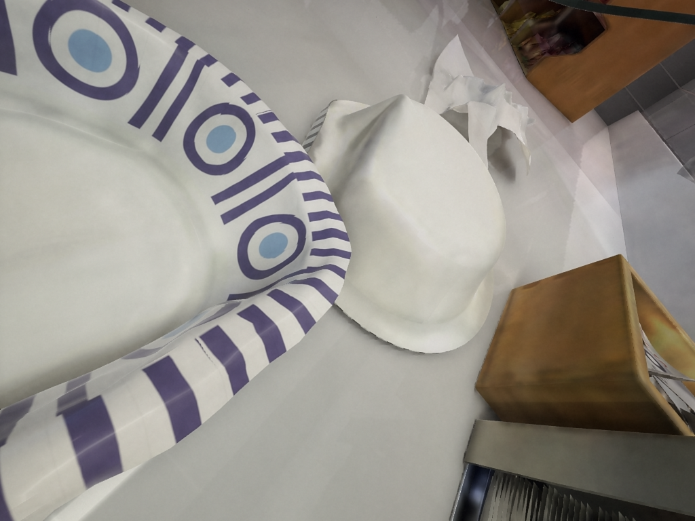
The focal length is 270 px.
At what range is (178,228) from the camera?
3.60 inches

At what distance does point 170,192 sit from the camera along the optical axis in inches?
3.80

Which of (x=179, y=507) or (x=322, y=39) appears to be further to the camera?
(x=322, y=39)

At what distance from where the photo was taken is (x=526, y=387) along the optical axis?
0.376ft

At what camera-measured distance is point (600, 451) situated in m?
0.084

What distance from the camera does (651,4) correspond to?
1.525 feet

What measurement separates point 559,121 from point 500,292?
0.609 metres

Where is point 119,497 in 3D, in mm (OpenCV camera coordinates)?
(-52, 54, 63)

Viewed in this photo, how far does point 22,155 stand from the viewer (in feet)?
0.253

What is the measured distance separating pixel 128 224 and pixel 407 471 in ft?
0.413

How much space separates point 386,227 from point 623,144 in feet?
3.705

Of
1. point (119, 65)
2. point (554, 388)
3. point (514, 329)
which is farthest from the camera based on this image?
point (514, 329)

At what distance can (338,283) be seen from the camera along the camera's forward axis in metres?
0.066

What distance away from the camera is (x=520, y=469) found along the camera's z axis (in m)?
0.095

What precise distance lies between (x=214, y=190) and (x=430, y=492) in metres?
0.134

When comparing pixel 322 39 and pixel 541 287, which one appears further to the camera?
pixel 322 39

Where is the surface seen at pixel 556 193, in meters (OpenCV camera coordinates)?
(0.262, -0.084, 0.344)
